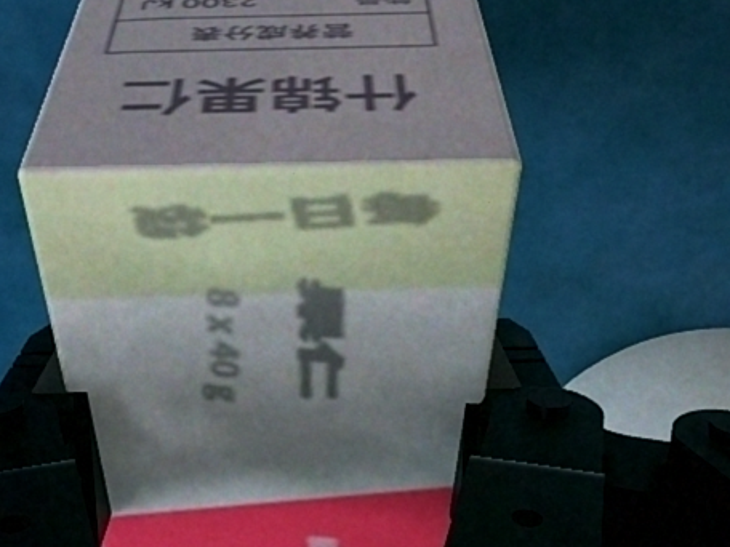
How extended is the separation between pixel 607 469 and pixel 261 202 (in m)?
0.05

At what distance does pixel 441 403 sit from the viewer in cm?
12.5

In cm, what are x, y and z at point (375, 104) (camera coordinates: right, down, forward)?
(0.1, -1.8, 11.0)

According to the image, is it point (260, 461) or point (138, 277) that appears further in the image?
point (260, 461)

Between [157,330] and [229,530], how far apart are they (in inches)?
1.48

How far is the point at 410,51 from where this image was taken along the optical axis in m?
0.12

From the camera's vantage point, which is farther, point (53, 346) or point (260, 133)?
point (53, 346)

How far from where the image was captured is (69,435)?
0.391 ft

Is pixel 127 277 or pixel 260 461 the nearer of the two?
pixel 127 277

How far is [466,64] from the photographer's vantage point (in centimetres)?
11.6

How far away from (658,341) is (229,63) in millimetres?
300

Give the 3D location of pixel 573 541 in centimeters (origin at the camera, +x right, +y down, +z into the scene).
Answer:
(1.7, 2.1, 8.5)

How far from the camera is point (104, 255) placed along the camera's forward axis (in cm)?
10.8

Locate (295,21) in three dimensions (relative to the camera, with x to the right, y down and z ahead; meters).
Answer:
(-0.008, -0.030, 0.124)

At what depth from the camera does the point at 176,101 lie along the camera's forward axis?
11.0 cm

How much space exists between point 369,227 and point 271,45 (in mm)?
27

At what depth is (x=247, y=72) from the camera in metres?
0.12

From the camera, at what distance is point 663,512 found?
11.1 centimetres

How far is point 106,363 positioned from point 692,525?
2.59 inches

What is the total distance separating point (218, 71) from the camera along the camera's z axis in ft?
0.38

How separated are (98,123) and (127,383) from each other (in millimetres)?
31
